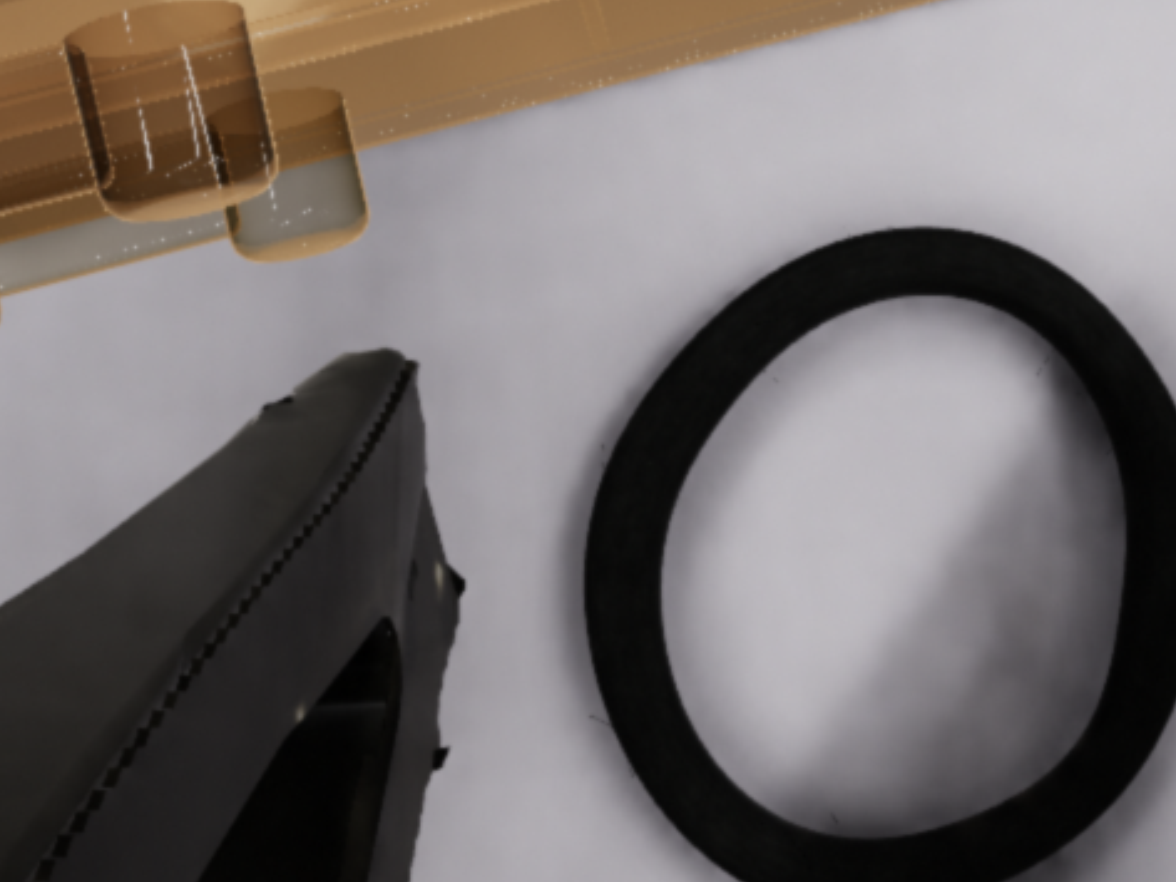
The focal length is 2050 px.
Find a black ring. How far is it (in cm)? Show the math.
Location: (1065, 311)
Edge pixels: (661, 811), (1133, 340)
Apparent span = √((1133 - 661)² + (811 - 340)²) = 667 px
Physical span ≈ 4.7 cm
Depth = focal length × physical span / apparent span = 2050 × 4.7 / 667 = 14.4 cm
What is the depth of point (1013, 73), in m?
0.16
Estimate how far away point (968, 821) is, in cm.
14.5
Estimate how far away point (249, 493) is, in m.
0.08
